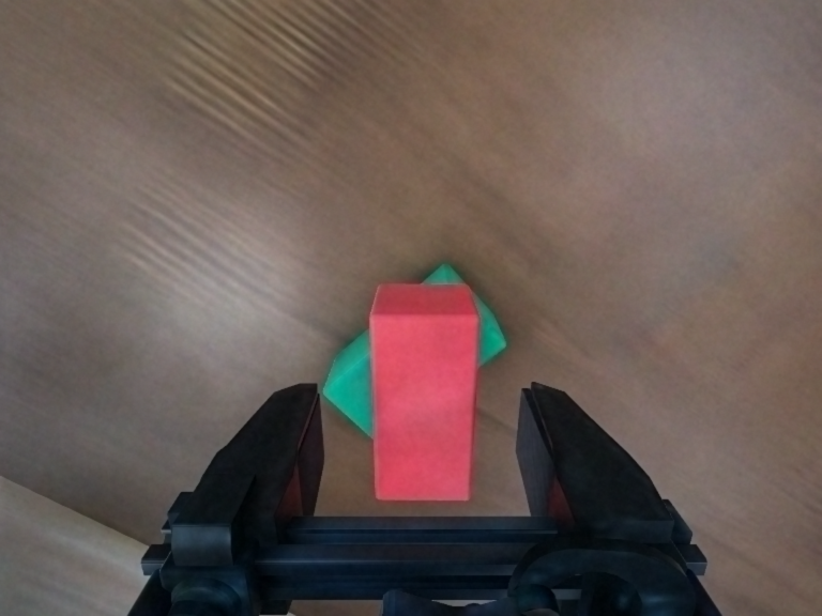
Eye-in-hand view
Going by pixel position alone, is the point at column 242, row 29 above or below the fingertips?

above

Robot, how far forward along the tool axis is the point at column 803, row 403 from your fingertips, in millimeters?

around 64 mm

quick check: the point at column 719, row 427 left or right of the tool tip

right

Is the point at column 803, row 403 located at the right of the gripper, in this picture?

yes

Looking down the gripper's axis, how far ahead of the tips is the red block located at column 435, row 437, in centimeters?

around 0.6 cm

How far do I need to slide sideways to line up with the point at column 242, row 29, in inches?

left by 2.3 in

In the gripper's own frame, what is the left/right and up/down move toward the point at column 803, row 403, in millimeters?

right by 165 mm / down by 33 mm

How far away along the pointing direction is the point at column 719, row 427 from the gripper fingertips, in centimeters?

around 6.4 cm

